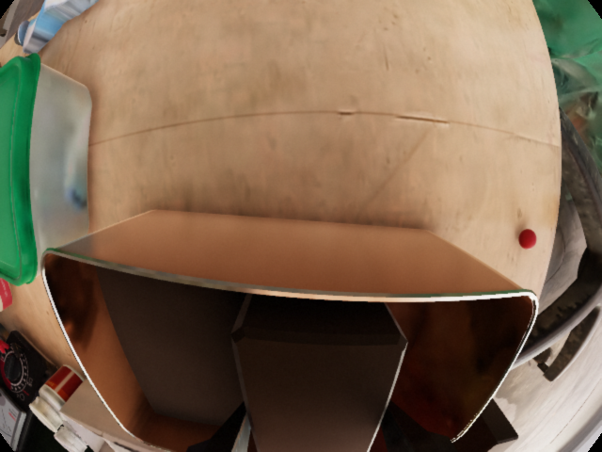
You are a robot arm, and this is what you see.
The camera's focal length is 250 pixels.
Should the TCP slide left or right to align with the white capped red bottle located at column 66, row 385? Tell me briefly. Left, as far as I can tell.
Teleop check — nudging the hand 160 mm forward, would it still be short of the white capped red bottle located at column 66, row 385? Yes or no? no
how far to strafe and how far to raise or lower to aim at the green lidded tub located at column 53, row 217
Answer in mm. Answer in a sentence. Move 150 mm left and 70 mm up to align with the green lidded tub located at column 53, row 217.
To aim straight at the white capped red bottle located at column 66, row 385, how far up or down in the gripper's frame should the gripper travel? Answer in mm. Tell me briefly. Shift 118 mm down to line up.
